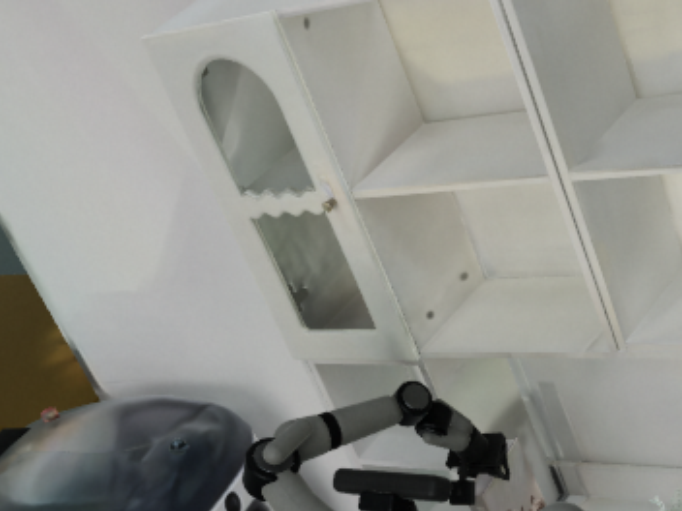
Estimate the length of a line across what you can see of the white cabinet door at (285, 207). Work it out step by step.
Actual size ≈ 64.4 cm
Endpoints: (207, 23), (351, 359)
Size in the image = √((351 − 207)² + (359 − 23)²) = 366 px
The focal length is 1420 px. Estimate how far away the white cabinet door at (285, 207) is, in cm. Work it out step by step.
Depth = focal length × actual size / size in the image = 1420 × 64.4 / 366 = 249.9 cm
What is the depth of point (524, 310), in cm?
251.0
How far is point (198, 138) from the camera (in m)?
2.45
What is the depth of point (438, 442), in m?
2.42
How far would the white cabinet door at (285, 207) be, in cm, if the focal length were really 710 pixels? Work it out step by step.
Depth = focal length × actual size / size in the image = 710 × 64.4 / 366 = 124.9 cm
